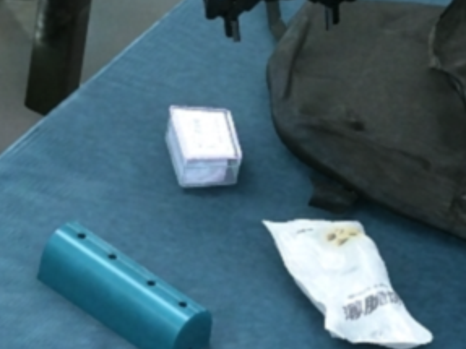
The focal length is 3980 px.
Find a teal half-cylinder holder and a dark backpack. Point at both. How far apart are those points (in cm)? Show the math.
Teal half-cylinder holder: at (112, 296), depth ≈ 370.7 cm
Dark backpack: at (405, 146), depth ≈ 397.1 cm
Gap in the image plane ≈ 32.0 cm
Depth gap = 397.1 - 370.7 = 26.4 cm
Distance = √(gap in the image plane² + depth gap²) = √(32.0² + 26.4²) = 41.5 cm
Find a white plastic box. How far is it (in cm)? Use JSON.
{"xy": [197, 130], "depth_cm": 393.8}
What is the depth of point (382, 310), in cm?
374.6
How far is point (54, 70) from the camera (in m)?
5.296
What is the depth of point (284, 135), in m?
3.966
